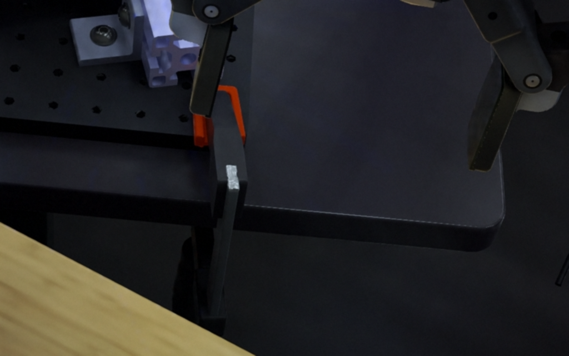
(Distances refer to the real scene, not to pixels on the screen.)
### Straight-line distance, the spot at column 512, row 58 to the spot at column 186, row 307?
597 millimeters

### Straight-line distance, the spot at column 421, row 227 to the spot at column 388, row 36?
147 millimeters

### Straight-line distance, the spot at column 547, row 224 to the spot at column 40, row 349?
1216 millimeters

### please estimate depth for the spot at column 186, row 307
1035 millimeters

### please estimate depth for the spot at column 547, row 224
1839 millimeters

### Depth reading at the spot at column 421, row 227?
895 millimeters

